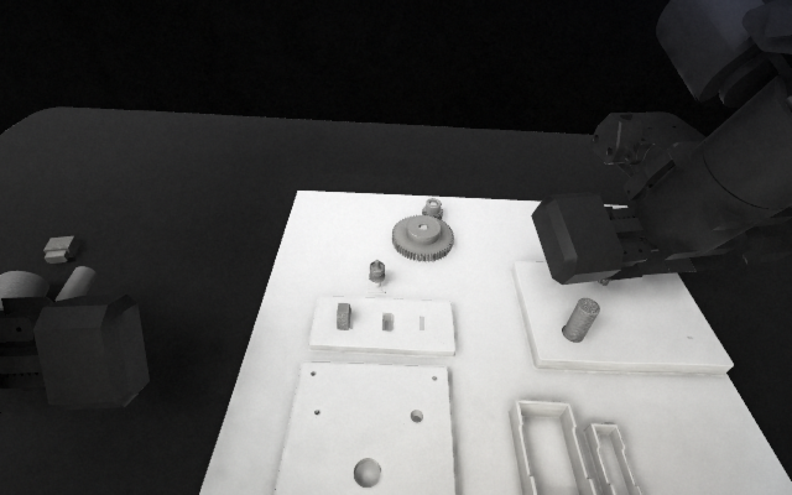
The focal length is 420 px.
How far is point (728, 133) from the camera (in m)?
0.225
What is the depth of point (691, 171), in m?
0.248
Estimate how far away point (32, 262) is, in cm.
39.8
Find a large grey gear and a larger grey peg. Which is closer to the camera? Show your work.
Large grey gear: at (428, 246), depth ≈ 41.0 cm
Larger grey peg: at (573, 324), depth ≈ 32.4 cm
Compare the depths: 32.4 < 41.0
Answer: larger grey peg
